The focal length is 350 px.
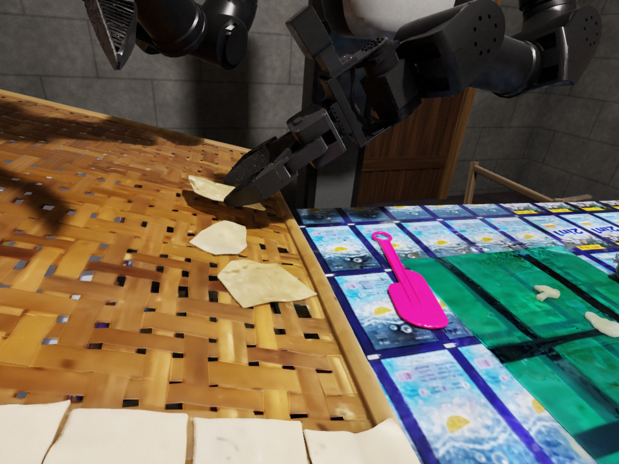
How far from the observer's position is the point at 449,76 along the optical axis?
1.363 feet

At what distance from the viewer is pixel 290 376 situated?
0.261 metres

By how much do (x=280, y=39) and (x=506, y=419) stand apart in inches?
81.61

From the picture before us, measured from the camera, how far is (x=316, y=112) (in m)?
0.439

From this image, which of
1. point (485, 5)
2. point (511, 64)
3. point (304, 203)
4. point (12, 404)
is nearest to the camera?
point (12, 404)

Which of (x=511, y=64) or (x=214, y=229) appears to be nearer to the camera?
(x=214, y=229)

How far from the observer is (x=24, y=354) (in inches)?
8.16

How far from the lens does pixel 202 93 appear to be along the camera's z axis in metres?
1.930

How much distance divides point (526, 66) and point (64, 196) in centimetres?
63.9

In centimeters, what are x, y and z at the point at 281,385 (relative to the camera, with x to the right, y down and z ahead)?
(-2.0, 10.9, 25.1)

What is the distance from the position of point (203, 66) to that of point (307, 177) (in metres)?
1.365

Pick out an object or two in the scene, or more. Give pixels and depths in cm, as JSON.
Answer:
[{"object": "woven bamboo tray", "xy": [9, 365], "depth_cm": 19.8}, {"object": "pink plastic spatula", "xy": [422, 307], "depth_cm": 38.6}, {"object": "flat dough sheet", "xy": [198, 184], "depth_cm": 46.5}]

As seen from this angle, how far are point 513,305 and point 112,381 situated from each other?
401 millimetres

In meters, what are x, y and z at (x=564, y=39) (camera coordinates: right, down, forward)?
(0.360, -0.272, 0.514)

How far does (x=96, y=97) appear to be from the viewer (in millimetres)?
1774

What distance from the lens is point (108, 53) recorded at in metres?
0.238

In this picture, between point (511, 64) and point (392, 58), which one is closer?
point (392, 58)

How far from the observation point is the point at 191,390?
0.731ft
